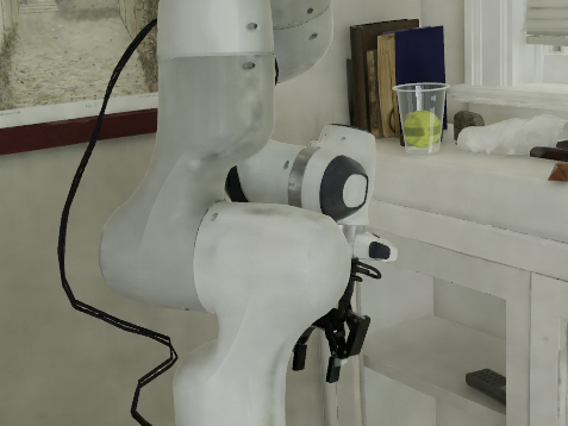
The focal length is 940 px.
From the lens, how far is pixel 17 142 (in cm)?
145.0

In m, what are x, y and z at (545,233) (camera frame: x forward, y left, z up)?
(1.393, -0.377, -0.030)

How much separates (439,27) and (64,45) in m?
0.719

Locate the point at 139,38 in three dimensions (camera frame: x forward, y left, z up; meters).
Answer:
(0.912, 0.140, 0.170)

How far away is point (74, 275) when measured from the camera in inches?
61.67

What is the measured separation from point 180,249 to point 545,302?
73.0 cm

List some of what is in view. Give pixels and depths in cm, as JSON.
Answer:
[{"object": "small worn book", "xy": [373, 112], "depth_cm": 177.4}, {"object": "clear plastic cup", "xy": [418, 112], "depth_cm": 158.9}, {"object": "white crumpled sheet", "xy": [524, 136], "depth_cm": 155.1}]

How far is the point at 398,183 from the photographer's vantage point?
162.7 centimetres

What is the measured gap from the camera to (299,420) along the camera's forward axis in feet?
6.285

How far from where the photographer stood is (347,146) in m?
1.249

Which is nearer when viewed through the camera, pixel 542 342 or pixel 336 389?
pixel 542 342

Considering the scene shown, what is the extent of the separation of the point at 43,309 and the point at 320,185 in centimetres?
60.2

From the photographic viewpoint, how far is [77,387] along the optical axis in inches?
63.21

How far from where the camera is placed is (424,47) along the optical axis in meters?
1.775

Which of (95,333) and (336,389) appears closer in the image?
(95,333)

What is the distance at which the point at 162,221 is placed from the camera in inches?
34.45

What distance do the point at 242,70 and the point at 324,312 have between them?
231 millimetres

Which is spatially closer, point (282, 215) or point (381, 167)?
point (282, 215)
